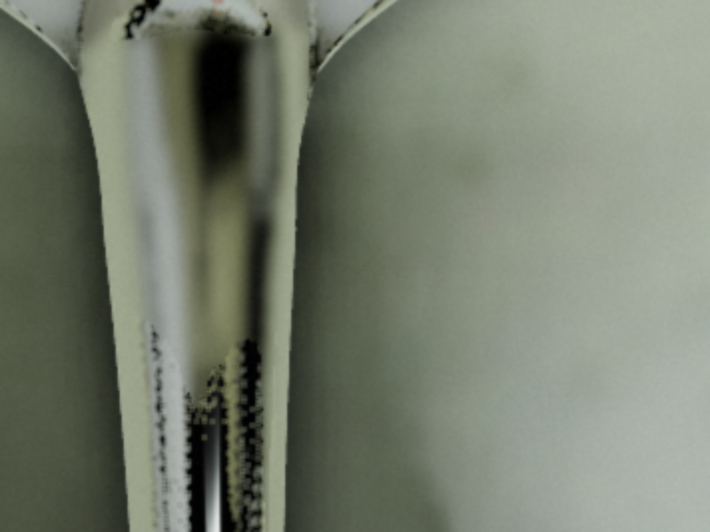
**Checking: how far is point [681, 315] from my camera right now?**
4.8 inches.

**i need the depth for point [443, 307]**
4.7 inches.

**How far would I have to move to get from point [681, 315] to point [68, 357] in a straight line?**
2.0 inches.

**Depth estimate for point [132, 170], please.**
4.1 inches.

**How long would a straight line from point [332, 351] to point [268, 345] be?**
0.5 inches.

